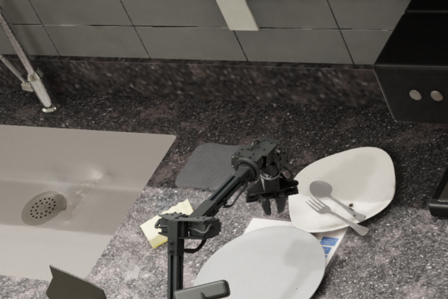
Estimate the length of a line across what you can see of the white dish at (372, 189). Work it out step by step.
Actual span ≈ 21.2 cm
Edges: (288, 206), (394, 174)
Span in the image = √((394 - 288)² + (206 - 174)²) = 111 px
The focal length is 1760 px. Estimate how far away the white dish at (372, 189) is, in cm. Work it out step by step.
Distance = focal length · actual span / span in the image = 1760 · 21.2 / 111 = 336.1 cm
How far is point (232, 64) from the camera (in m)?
3.627
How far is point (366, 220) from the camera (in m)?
3.298
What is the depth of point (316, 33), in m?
3.447
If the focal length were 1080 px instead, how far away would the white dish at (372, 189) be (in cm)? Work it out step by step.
Distance = focal length · actual span / span in the image = 1080 · 21.2 / 111 = 206.3 cm
